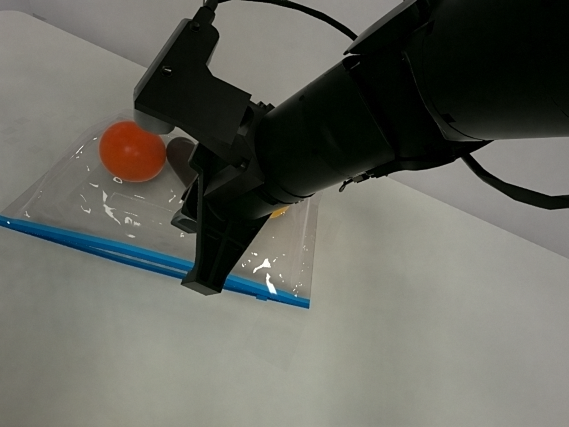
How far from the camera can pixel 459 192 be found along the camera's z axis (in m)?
0.569

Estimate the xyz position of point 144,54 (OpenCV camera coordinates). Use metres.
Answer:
(-0.276, -0.314, 0.657)

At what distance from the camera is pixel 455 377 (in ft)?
1.206

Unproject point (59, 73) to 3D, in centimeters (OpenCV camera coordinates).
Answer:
(-38.5, -23.9, 57.1)

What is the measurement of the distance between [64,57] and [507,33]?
73.9cm

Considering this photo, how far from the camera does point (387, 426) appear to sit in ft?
1.039

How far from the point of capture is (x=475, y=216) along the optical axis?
0.584m

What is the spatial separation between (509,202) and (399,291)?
0.277 m

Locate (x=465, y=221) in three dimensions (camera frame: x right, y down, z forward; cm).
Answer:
(30.5, 1.4, 56.2)

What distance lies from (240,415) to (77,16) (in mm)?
766

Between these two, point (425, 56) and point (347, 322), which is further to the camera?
point (347, 322)

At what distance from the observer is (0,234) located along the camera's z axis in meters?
0.354

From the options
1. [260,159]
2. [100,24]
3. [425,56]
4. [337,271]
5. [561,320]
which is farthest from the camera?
[100,24]

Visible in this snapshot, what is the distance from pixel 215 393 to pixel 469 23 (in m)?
0.321

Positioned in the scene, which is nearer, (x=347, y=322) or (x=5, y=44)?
(x=347, y=322)

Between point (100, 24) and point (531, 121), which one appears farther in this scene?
point (100, 24)

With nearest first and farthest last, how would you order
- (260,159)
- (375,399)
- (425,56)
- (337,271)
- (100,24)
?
(425,56)
(260,159)
(375,399)
(337,271)
(100,24)

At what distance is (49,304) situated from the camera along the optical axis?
0.318 meters

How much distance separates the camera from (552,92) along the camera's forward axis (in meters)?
0.074

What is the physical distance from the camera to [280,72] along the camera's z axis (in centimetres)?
57.0

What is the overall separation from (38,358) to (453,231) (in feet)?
1.819

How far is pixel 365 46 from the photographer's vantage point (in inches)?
4.99

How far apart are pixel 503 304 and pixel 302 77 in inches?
17.90
